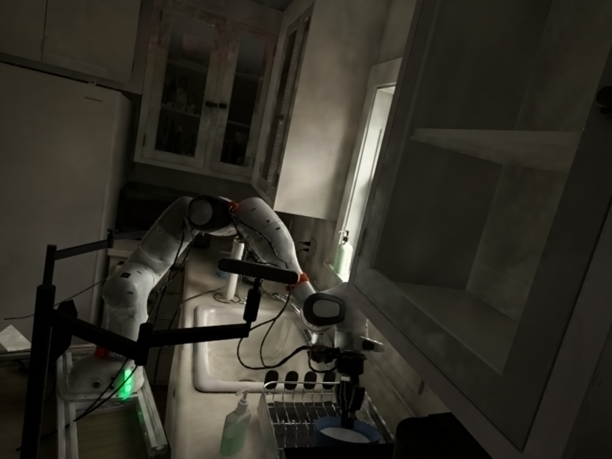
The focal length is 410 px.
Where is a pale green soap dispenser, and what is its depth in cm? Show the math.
Location: (342, 257)
Edges: (340, 273), (346, 241)
Apparent span = √((346 − 340)² + (273 − 241)²) = 33 px
Actual span ≈ 14.8 cm
Depth = focal length × actual span / apparent span = 410 × 14.8 / 33 = 183.9 cm
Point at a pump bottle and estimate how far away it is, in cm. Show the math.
Location: (232, 445)
Edges: (228, 456), (239, 413)
Apparent span = √((239 − 228)² + (456 − 413)²) = 44 px
Actual span ≈ 11.0 cm
Depth = focal length × actual span / apparent span = 410 × 11.0 / 44 = 102.5 cm
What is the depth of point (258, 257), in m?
2.194
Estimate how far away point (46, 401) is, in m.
1.176
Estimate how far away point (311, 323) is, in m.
1.050
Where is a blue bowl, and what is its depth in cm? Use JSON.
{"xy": [323, 442], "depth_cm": 97.6}
